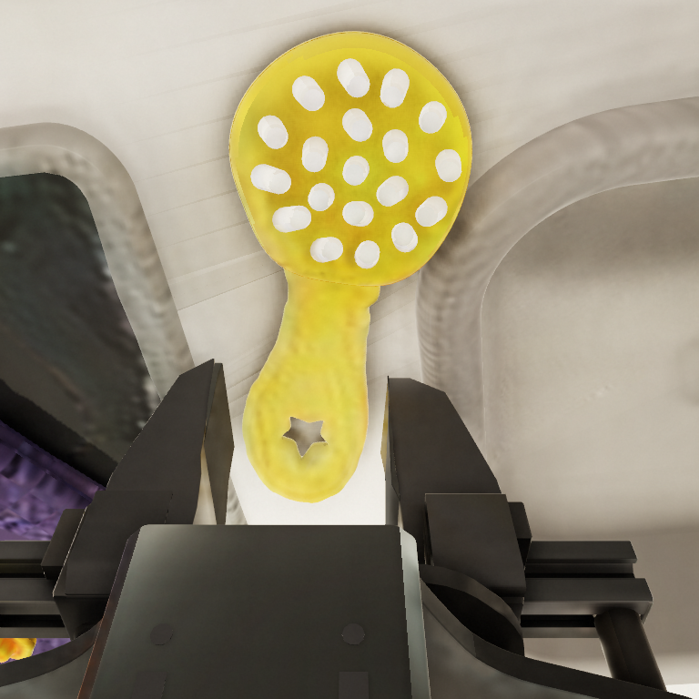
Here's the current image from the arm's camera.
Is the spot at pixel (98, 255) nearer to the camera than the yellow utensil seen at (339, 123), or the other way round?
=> yellow utensil seen at (339, 123)
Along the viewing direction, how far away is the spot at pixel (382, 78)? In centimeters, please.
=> 11.2
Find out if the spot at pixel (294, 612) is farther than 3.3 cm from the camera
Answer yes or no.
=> yes
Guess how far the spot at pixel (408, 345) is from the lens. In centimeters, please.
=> 15.2
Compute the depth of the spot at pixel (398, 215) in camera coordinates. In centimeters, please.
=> 11.8
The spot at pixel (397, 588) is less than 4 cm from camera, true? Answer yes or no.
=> no
